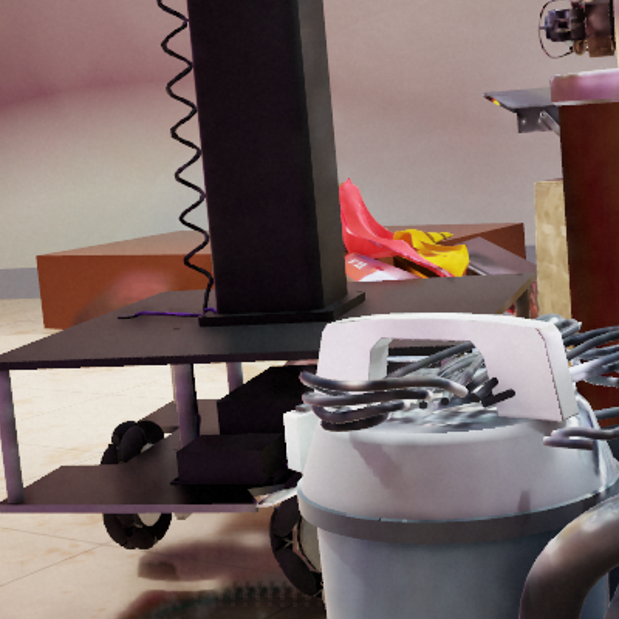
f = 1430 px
- Which one is less deep in the scene, the spot at pixel (542, 208) or the spot at pixel (595, 149)?
Options: the spot at pixel (542, 208) | the spot at pixel (595, 149)
- the spot at pixel (595, 149)
- Q: distance between the spot at pixel (242, 146) and the spot at pixel (542, 208)?
Options: 47 centimetres | 212 centimetres | 100 centimetres
- 100 centimetres
- depth of the spot at pixel (537, 112) relative to the spot at pixel (571, 135), how much more
Options: 43 centimetres | 93 centimetres | 19 centimetres
- 93 centimetres
- Farther one, the spot at pixel (242, 146) or the spot at pixel (58, 423)?
Options: the spot at pixel (242, 146) | the spot at pixel (58, 423)
- the spot at pixel (58, 423)
- What's the depth of the spot at pixel (304, 254) in this frame?
Options: 174 centimetres | 247 centimetres | 352 centimetres
- 174 centimetres
